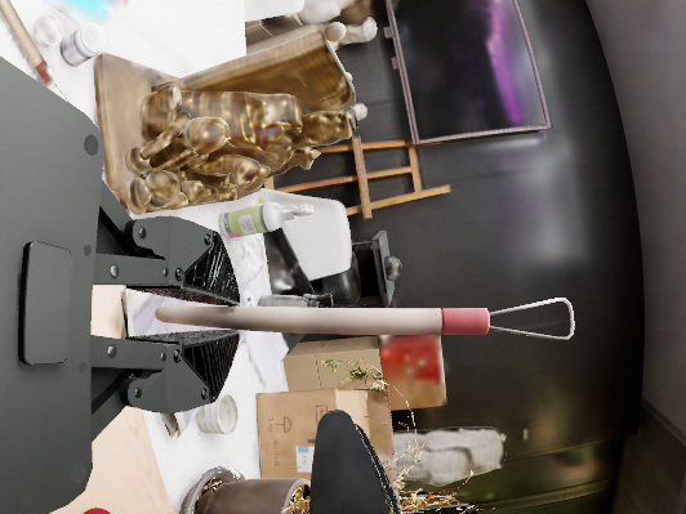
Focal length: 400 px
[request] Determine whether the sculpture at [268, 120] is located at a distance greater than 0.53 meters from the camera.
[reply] Yes.
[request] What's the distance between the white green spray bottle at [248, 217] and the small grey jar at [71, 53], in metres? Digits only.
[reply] 0.530
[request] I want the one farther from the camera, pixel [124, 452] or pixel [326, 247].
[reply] pixel [326, 247]
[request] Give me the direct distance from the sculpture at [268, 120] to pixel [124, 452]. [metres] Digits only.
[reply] 0.626
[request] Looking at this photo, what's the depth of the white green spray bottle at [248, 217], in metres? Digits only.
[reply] 0.891
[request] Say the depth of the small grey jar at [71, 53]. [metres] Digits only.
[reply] 0.448
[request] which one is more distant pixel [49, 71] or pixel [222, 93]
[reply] pixel [222, 93]
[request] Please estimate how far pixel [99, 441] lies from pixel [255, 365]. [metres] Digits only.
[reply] 0.541
